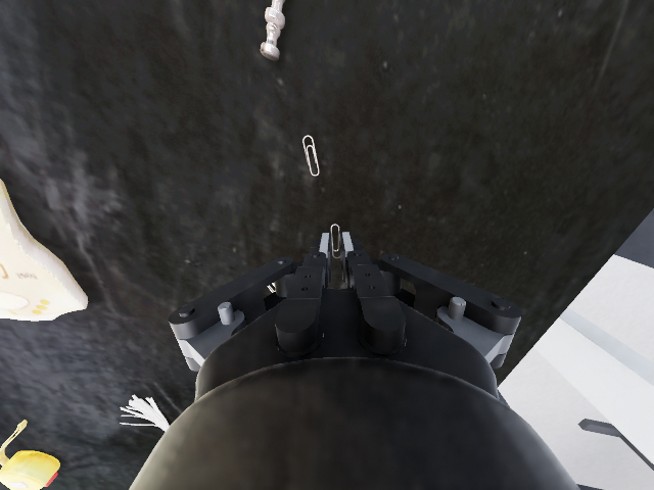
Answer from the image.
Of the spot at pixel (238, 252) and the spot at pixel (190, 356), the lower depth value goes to the spot at pixel (190, 356).
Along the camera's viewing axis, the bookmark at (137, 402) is 11.4 inches out.
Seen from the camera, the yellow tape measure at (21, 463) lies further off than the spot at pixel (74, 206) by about 6.2 inches.
